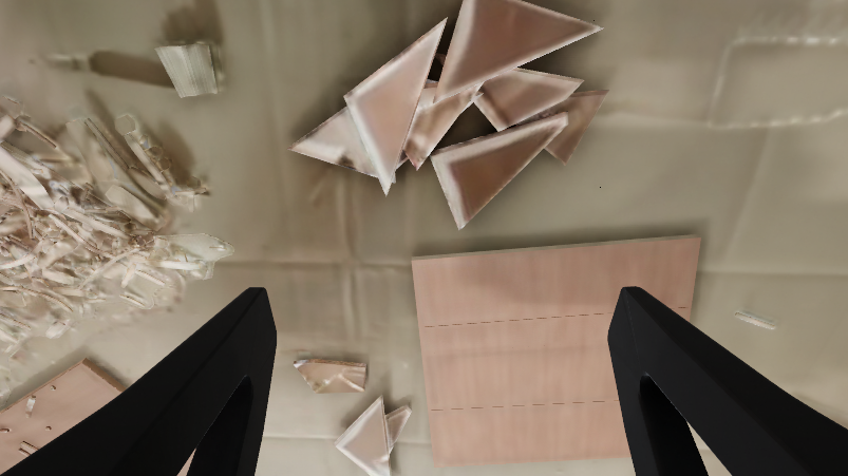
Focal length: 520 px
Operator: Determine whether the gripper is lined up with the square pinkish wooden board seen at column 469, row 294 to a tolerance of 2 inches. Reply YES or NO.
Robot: NO.
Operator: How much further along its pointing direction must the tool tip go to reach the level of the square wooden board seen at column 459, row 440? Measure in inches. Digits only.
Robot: 3.3
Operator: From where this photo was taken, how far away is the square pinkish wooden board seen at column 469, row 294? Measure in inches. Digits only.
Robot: 9.1
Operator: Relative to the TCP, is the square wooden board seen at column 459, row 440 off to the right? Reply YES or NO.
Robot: YES.
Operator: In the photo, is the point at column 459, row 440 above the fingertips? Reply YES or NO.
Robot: NO.
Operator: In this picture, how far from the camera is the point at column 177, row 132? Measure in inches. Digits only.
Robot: 7.9
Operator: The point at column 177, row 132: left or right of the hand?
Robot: left
